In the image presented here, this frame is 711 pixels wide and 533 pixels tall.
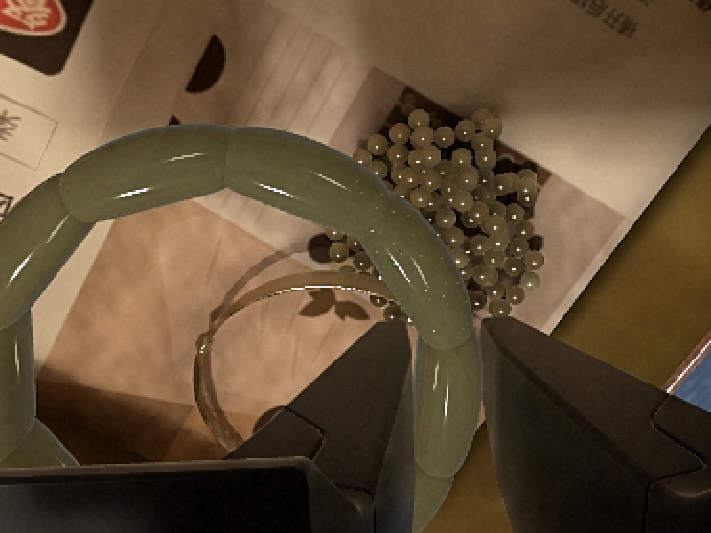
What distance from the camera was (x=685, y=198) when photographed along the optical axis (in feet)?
0.548

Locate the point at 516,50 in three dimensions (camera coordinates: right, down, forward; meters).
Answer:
(0.033, -0.044, 0.164)

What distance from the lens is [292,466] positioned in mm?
34

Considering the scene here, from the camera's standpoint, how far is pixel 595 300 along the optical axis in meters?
0.180

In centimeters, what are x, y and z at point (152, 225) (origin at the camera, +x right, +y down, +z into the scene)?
(-4.5, -0.9, 17.8)

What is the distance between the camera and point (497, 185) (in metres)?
0.166

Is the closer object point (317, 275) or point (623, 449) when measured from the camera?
point (623, 449)

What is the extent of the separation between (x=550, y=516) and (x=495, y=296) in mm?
101

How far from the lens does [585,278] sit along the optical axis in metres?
0.184

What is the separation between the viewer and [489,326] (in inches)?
3.96

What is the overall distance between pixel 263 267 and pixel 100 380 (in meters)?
0.050

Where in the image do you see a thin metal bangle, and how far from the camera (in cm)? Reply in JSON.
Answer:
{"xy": [298, 278], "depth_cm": 16.8}

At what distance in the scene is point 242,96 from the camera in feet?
0.550

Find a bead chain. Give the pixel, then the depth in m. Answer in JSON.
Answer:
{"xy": [466, 181], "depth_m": 0.162}

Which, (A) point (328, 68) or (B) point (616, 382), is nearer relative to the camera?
(B) point (616, 382)

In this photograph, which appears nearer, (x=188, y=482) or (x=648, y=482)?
(x=188, y=482)

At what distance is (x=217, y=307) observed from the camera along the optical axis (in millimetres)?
186

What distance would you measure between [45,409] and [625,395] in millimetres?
159
